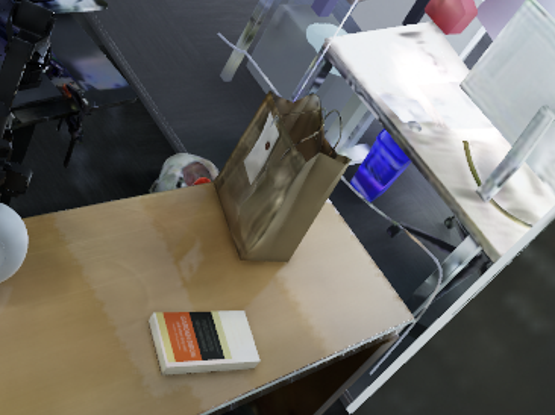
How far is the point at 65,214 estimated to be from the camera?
182.0 centimetres

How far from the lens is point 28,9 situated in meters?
1.717

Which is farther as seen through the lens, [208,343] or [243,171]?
[243,171]

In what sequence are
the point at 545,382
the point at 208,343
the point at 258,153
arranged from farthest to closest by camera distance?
the point at 545,382, the point at 258,153, the point at 208,343

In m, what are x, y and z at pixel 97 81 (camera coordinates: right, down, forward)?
(-0.473, -0.335, 2.244)

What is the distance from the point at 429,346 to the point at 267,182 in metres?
0.849

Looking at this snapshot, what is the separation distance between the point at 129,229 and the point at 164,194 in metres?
0.155

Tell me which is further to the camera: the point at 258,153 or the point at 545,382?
the point at 545,382

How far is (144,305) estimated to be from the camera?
1752mm

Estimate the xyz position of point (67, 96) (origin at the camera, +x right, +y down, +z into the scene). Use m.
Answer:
(-0.527, -0.280, 2.143)

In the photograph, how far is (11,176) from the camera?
1647mm

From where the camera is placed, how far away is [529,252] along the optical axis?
2.064 metres

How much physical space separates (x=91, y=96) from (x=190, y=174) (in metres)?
0.947

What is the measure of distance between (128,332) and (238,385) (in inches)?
10.01

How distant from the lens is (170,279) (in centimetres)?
182.7

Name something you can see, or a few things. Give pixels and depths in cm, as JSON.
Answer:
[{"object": "book", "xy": [200, 347], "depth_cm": 170.1}, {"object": "brown paper bag", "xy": [264, 165], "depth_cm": 190.2}]

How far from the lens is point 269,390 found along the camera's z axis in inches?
71.62

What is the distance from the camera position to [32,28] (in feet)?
5.675
